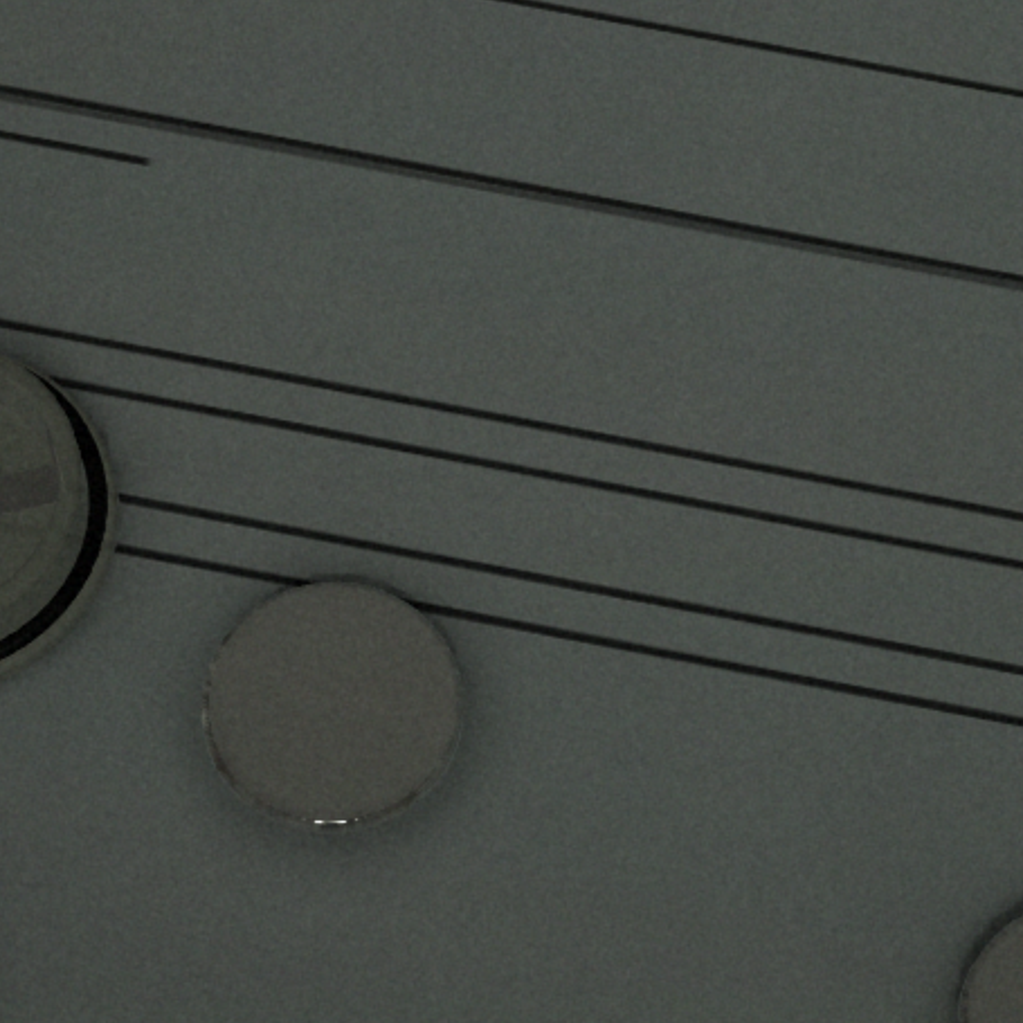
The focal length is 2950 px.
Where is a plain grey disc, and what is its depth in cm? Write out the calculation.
Pixel: (327, 698)
Edges: (202, 709), (462, 709)
Size in pixels = 462 - 202 = 260 px
True size ≈ 2.0 cm
Depth = focal length · true size / size in pixels = 2950 · 2.0 / 260 = 22.7 cm
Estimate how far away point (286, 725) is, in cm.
22.4
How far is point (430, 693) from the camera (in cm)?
22.5
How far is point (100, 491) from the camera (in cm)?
23.1
